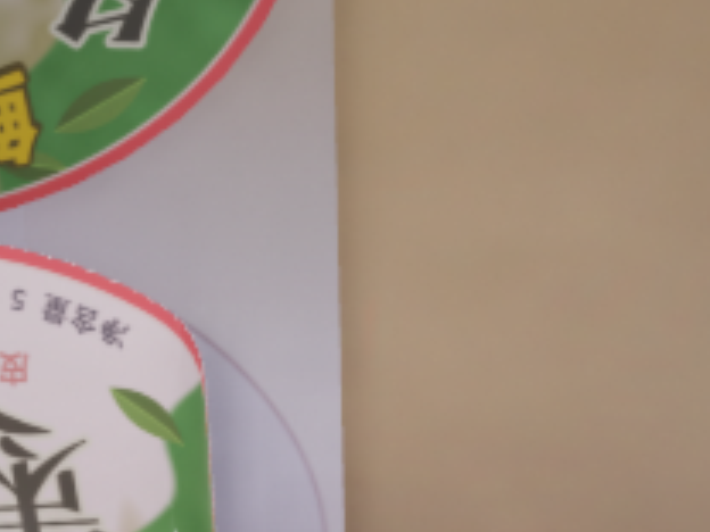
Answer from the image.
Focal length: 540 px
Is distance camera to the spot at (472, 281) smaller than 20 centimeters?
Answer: Yes
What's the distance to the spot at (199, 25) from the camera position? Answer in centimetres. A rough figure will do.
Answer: 9 centimeters
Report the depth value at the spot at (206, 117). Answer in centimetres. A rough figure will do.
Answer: 9 centimeters
